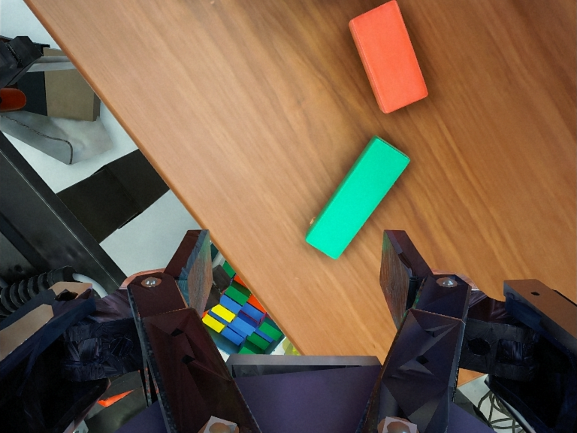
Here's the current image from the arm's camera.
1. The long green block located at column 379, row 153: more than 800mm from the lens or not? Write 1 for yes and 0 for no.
0
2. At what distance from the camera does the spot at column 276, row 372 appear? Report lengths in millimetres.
94
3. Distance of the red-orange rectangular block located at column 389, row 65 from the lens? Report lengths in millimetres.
275
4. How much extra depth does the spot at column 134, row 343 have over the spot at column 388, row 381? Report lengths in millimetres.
37
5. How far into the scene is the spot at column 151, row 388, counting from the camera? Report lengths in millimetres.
91
